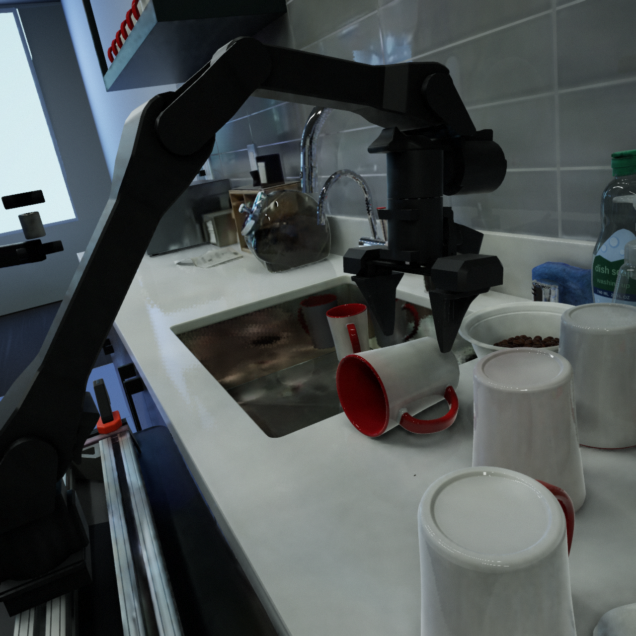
Q: Estimate how far from the lens the spot at pixel [305, 605] is.
A: 381 millimeters.
Q: Is the faucet at pixel [309, 182] at a shallower depth than the red white mug at pixel [386, 384]?
A: No.
Q: How far into the scene is the spot at pixel [242, 429], counting from the camera?
A: 636 millimeters.
